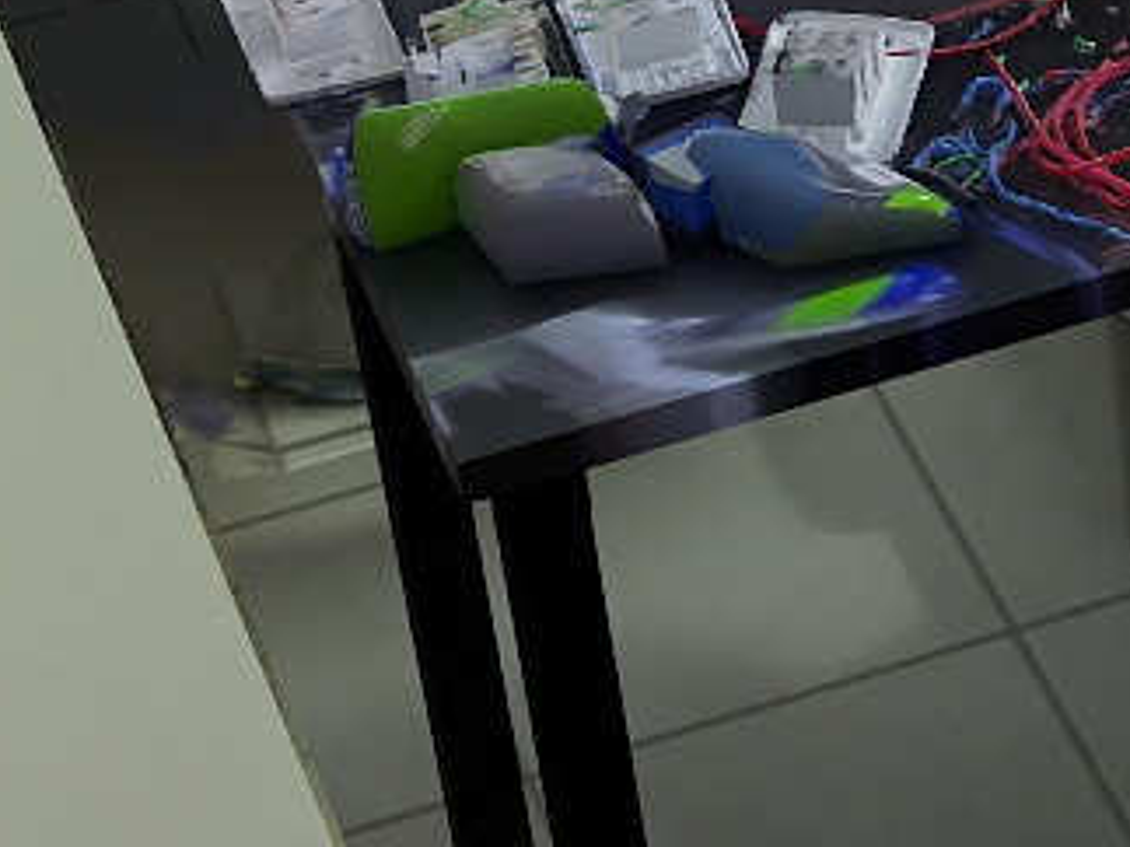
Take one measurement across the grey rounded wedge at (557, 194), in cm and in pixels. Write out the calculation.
Physical size ≈ 6.3 cm
Opposite edges: (552, 147), (568, 276)
Apparent size = √((568 − 552)² + (276 − 147)²) = 130 px
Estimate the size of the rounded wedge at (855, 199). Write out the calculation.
Physical size ≈ 11.0 cm
Opposite edges: (710, 199), (940, 199)
Apparent size = 940 − 710 = 230 px
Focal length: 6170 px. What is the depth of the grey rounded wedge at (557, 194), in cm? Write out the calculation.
Depth = focal length × physical size / apparent size = 6170 × 6.3 / 130 = 299.0 cm
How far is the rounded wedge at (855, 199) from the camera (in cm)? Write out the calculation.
Depth = focal length × physical size / apparent size = 6170 × 11.0 / 230 = 295.1 cm
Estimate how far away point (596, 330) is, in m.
2.905
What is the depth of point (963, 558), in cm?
388.0
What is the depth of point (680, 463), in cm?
398.6
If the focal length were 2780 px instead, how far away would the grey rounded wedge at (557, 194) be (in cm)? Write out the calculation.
Depth = focal length × physical size / apparent size = 2780 × 6.3 / 130 = 134.7 cm
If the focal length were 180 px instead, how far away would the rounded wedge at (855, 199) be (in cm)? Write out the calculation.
Depth = focal length × physical size / apparent size = 180 × 11.0 / 230 = 8.6 cm
